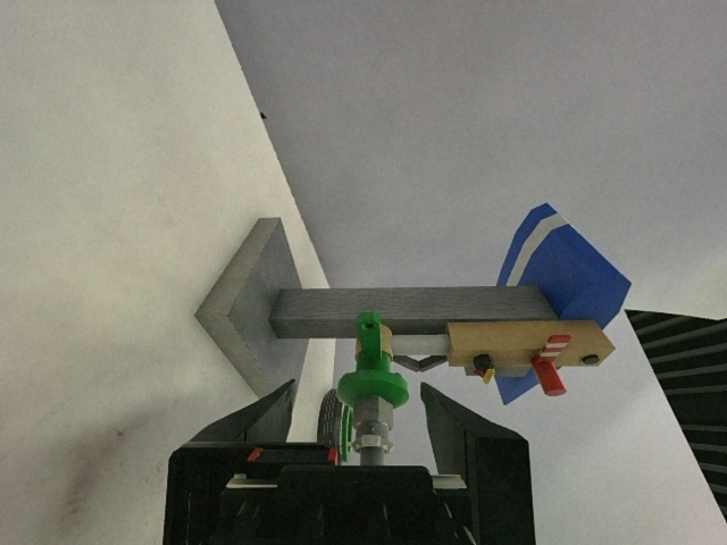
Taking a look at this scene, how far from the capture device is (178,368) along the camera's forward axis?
18.4cm

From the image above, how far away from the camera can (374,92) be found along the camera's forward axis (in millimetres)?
318

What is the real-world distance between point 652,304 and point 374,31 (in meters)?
1.093

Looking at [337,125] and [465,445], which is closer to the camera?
[465,445]

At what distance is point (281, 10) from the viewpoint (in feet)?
0.843

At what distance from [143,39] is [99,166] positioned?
9.4 cm

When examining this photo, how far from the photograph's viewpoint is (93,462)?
0.129 m

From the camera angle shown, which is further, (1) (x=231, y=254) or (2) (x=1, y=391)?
(1) (x=231, y=254)

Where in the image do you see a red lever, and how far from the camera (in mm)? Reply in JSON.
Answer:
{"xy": [552, 386], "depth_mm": 210}

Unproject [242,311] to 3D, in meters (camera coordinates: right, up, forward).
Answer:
(-0.101, -0.033, 0.216)

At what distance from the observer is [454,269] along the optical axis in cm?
67.5

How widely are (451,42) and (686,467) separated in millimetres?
1089

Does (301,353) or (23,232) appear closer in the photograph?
(23,232)

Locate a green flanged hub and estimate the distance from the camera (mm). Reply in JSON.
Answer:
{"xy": [377, 400], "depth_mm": 203}

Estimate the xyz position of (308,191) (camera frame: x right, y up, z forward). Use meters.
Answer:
(-0.097, 0.143, 0.458)

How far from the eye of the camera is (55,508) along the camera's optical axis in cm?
11.4

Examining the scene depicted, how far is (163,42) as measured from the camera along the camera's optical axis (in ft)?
0.576

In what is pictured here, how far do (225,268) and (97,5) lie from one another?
6.68 inches

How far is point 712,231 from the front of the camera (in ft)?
1.707
